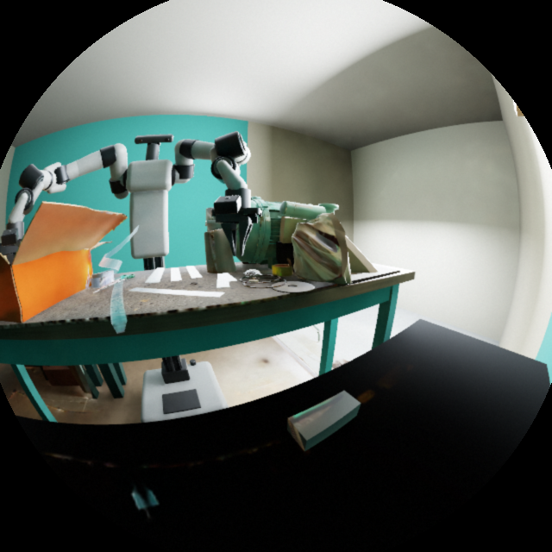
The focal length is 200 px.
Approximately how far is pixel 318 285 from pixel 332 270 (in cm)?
4.9

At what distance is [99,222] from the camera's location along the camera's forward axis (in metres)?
0.32

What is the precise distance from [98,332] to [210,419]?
0.24 metres

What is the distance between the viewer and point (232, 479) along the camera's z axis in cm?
17.3

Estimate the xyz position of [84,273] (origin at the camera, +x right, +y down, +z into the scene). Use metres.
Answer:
(-0.491, -0.006, 0.360)

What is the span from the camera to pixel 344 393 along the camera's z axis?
30.9cm

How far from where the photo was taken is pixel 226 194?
402 millimetres

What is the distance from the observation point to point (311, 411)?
0.901ft

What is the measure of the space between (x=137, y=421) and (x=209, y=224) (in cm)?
122.3

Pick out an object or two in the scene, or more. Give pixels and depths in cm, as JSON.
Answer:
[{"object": "camouflage bag", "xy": [326, 262], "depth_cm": 45.2}, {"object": "big cardboard box", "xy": [72, 231], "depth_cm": 24.2}, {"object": "long translucent strip", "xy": [116, 319], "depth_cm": 22.3}, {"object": "cutting disc", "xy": [283, 288], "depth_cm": 38.7}, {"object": "blue lined strip", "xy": [188, 291], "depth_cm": 36.1}]

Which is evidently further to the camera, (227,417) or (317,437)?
(227,417)

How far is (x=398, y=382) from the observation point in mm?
352

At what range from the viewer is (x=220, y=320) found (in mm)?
321

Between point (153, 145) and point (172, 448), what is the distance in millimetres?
1003

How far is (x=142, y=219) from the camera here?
68.0cm

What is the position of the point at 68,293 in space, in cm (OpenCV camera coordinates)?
(-48.0, 4.1, 29.5)

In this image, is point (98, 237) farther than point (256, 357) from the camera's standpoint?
No
